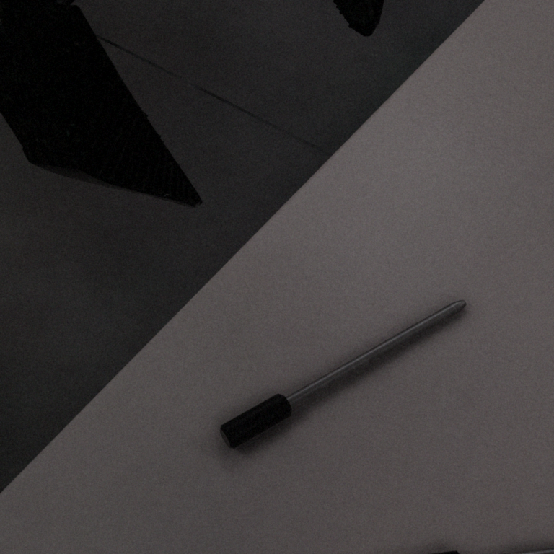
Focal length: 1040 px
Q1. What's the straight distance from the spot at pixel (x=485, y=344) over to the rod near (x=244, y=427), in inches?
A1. About 5.2 inches apart.

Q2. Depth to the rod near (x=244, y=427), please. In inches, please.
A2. I'd estimate 19.5 inches.

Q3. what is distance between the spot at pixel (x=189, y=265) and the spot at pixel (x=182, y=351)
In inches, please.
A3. About 41.2 inches apart.

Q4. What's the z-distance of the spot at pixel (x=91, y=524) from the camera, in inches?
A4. It's 19.1 inches away.

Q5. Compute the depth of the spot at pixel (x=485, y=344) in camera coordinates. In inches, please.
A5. 20.9 inches.

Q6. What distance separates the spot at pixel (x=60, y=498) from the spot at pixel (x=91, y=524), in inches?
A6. roughly 0.8 inches

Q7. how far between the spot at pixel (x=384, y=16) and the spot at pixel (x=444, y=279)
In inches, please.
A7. roughly 56.5 inches

